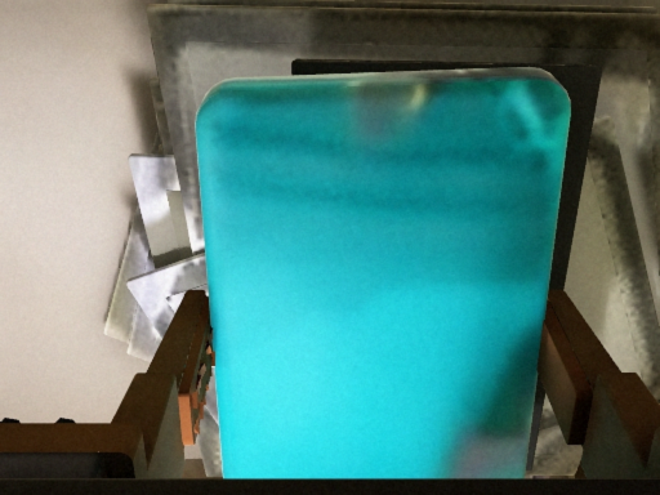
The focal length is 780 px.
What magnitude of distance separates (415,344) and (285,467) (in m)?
0.043

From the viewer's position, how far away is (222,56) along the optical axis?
17.2 cm

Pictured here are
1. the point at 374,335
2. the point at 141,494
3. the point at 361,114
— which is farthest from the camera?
the point at 374,335

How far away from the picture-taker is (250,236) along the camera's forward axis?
149 mm

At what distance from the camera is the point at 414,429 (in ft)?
0.556

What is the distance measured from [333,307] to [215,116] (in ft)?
0.146

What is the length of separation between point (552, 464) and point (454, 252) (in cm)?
10.9

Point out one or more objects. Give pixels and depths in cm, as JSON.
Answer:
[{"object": "teal card holder", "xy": [315, 208], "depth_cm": 14.6}]

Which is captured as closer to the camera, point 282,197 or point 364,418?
point 282,197

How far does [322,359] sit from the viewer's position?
161 millimetres

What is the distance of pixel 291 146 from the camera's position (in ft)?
0.462

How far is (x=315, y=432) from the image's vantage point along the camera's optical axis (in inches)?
6.68

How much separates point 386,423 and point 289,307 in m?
0.036

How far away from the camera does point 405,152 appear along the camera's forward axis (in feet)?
0.464

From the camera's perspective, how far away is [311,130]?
0.458ft

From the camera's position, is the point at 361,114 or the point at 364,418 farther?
the point at 364,418

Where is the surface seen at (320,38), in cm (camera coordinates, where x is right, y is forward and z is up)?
(-0.2, 17.0, 4.6)

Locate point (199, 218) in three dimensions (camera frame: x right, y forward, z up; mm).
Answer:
(-32, 191, 7)
